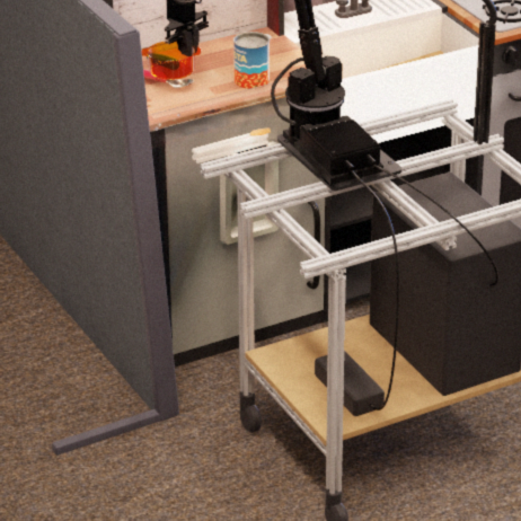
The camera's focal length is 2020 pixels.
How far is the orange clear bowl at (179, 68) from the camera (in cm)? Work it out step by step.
Actual size ~ 8.1 cm
Opposite edges: (148, 60), (195, 60)
Size in the image = 195 - 148 = 47 px
Depth = focal length * actual size / size in the image = 2020 * 8.1 / 47 = 348.1 cm
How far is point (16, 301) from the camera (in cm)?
392.7
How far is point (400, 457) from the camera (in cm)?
351.0
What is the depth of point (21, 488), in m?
3.434
